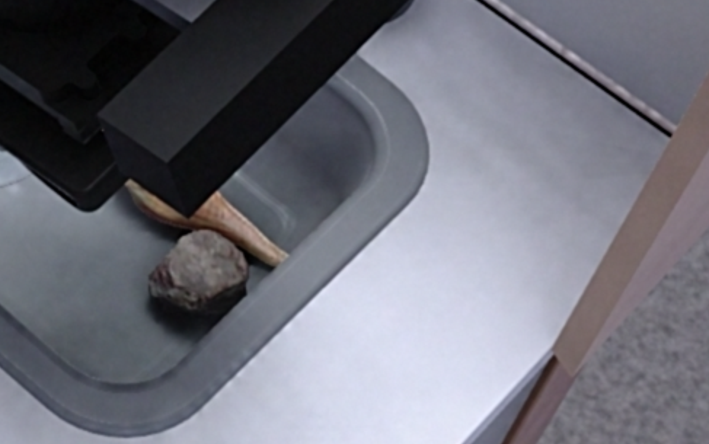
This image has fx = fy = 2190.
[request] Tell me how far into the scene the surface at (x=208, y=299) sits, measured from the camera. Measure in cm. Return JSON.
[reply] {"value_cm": 78.6}
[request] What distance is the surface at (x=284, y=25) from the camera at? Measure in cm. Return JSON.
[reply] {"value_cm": 54.7}
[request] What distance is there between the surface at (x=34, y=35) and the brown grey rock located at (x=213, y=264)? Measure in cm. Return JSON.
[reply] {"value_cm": 20.8}
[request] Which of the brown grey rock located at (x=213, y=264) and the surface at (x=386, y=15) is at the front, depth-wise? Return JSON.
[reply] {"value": "surface at (x=386, y=15)"}
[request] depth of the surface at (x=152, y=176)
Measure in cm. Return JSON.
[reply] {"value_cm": 54.5}
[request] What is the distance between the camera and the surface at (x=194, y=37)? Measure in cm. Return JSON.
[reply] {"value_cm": 54.9}
